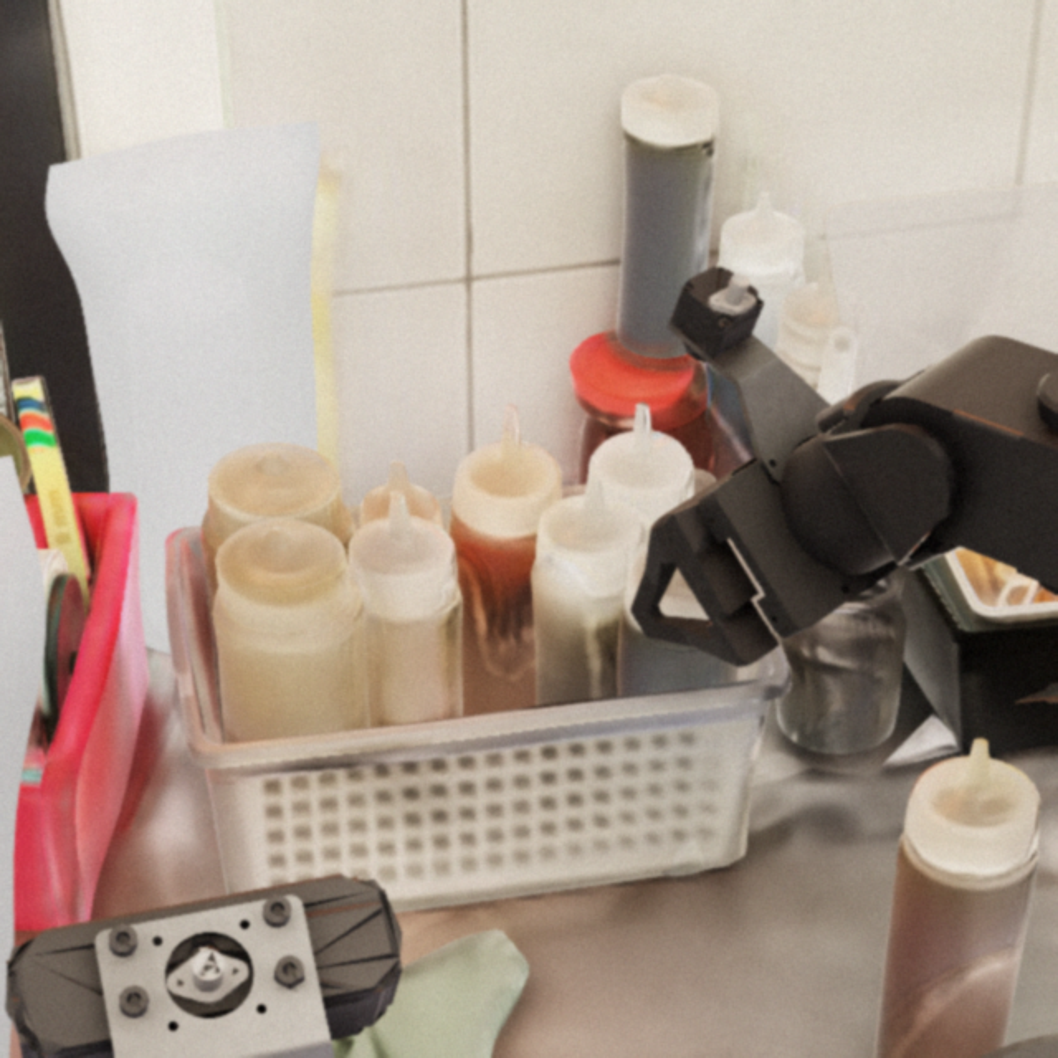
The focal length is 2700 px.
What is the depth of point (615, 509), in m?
1.189
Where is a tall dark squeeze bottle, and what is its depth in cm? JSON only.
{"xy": [673, 220], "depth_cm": 135.1}
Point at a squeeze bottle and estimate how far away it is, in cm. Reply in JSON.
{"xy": [972, 971], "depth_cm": 105.7}
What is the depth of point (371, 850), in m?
1.179
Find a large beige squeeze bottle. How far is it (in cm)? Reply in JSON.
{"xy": [262, 605], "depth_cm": 111.4}
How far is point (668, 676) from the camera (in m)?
1.157
